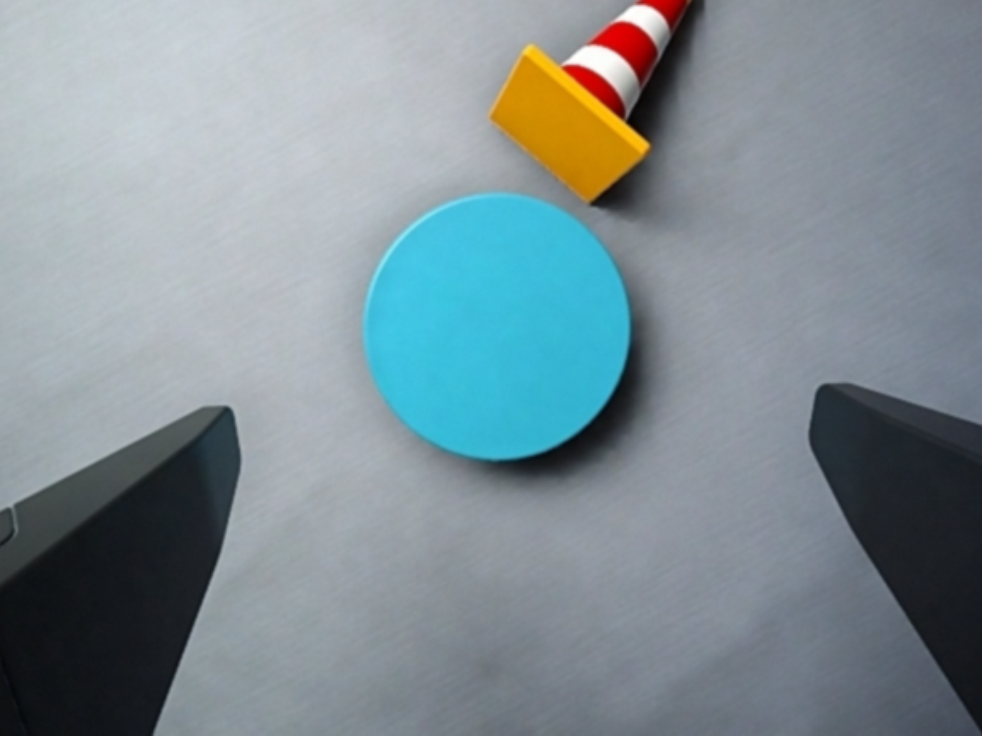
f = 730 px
| fingers to the spot at pixel (x=471, y=106) forward along the gripper's pointing direction (centimeters) | 6.2 |
| forward reach from the jaw tips to the blue round block at (x=496, y=293) (centimeters) | 3.5 |
| the spot at pixel (x=261, y=661) L/R of the jaws | left |
| sideways move to the blue round block at (x=496, y=293) (centimeters; count left as positive) | 0.2 |
| the blue round block at (x=496, y=293) up/down offset (gripper frame) (centimeters; count down as positive) | -0.9 |
